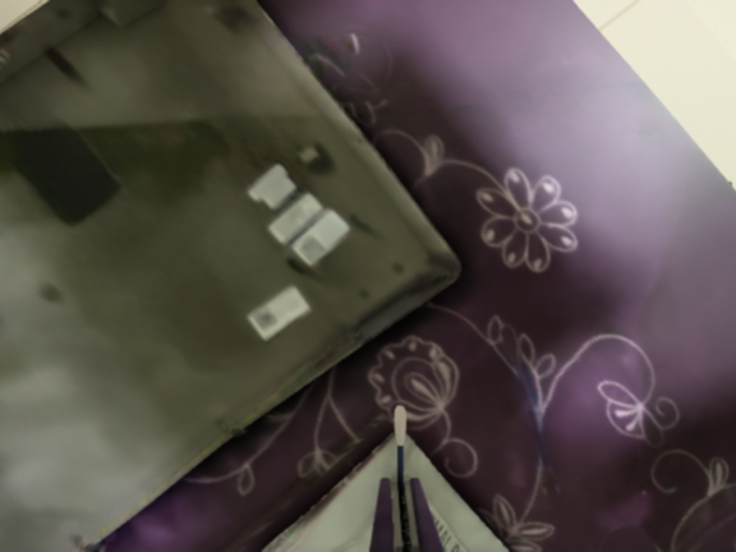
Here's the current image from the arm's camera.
In this picture, how far from the camera is pixel (x=631, y=423)?
A) 37 centimeters
B) 23 centimeters
B)
In this picture, how far from the camera is pixel (x=415, y=97)?
A) 36 centimeters
B) 23 centimeters
B)
In this picture, how far from the camera is pixel (x=323, y=268)?
A) 23 centimeters
B) 45 centimeters
C) 90 centimeters
A)
